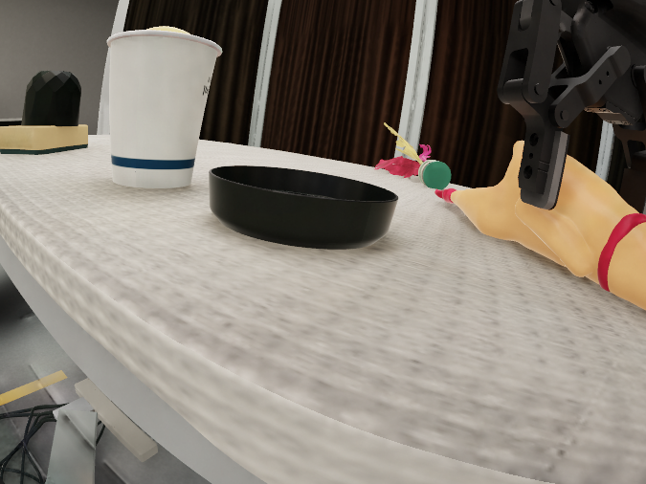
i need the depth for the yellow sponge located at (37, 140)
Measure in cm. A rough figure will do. 27 cm
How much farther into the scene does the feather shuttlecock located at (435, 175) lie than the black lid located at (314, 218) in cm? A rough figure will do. 32 cm
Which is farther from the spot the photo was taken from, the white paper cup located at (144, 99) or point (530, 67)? The white paper cup located at (144, 99)
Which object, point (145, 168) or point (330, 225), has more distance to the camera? Point (145, 168)
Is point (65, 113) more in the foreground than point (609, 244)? No
